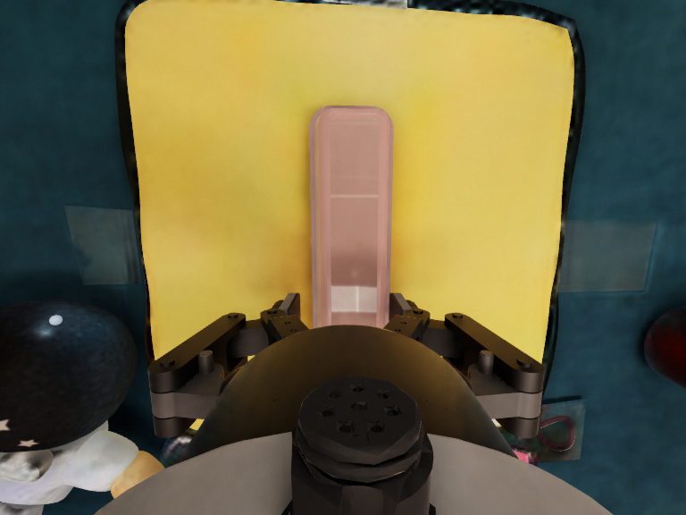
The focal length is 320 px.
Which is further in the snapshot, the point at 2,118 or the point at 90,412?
the point at 2,118

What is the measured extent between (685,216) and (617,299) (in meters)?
0.075

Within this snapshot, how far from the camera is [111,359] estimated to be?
0.602 ft

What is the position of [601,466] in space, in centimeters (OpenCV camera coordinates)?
(21.3, 17.2, 26.5)

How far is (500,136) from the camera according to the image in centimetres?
21.3

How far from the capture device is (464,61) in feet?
0.669

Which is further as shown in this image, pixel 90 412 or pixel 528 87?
pixel 528 87

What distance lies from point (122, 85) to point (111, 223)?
0.086m

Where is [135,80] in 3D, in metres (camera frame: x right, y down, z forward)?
(-0.127, -0.108, 0.196)

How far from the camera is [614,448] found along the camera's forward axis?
262mm

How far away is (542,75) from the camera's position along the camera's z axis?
20.8 centimetres

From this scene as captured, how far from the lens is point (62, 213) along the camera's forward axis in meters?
0.210

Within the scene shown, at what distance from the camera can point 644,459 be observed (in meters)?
0.266

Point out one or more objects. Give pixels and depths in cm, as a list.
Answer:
- clear tape [600,267]: 23.6 cm
- long pink box [341,275]: 19.6 cm

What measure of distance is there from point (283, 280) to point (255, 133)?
0.097 m

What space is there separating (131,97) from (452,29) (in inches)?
7.99

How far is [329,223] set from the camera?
190 mm

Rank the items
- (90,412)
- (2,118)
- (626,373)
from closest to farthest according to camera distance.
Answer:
(90,412) < (2,118) < (626,373)
